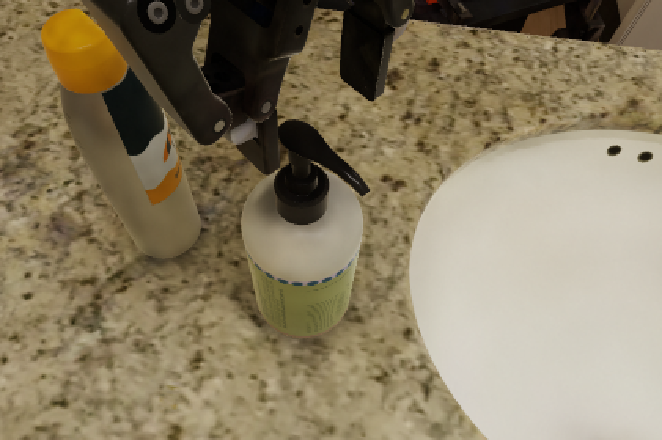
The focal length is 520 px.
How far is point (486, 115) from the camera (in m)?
0.462
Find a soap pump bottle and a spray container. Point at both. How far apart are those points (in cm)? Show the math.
Soap pump bottle: pixel (302, 255), depth ≈ 26.1 cm
Spray container: pixel (101, 120), depth ≈ 26.1 cm
Difference in the image plane ≈ 12.1 cm
Depth difference = 26.1 − 26.1 = 0.0 cm
Straight-line distance = √(difference in the image plane² + depth difference²) = √(12.1² + 0.0²) = 12.1 cm
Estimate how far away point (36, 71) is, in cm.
49.0
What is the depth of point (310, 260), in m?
0.262
